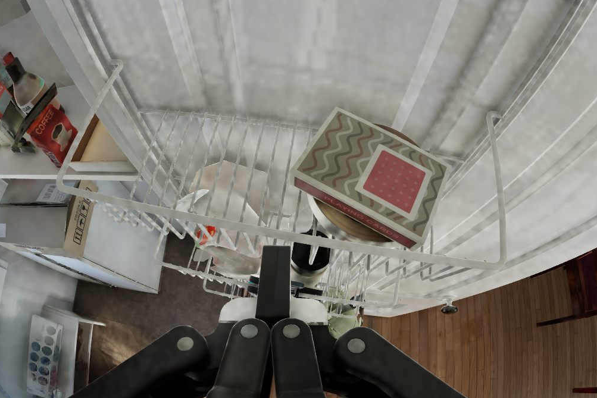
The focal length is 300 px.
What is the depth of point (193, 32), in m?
0.184
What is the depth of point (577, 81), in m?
0.129
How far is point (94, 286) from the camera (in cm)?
152.6
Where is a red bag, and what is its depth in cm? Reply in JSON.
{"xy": [53, 122], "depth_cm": 45.9}
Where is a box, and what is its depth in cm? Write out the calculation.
Pixel: (379, 168)
Opposite edges: (310, 141), (436, 211)
Size in the image = sqrt((436 - 310)**2 + (211 - 141)**2) = 144 px
Real size ~ 9.3 cm
Depth = focal length * real size / size in the image = 300 * 9.3 / 144 = 19.4 cm
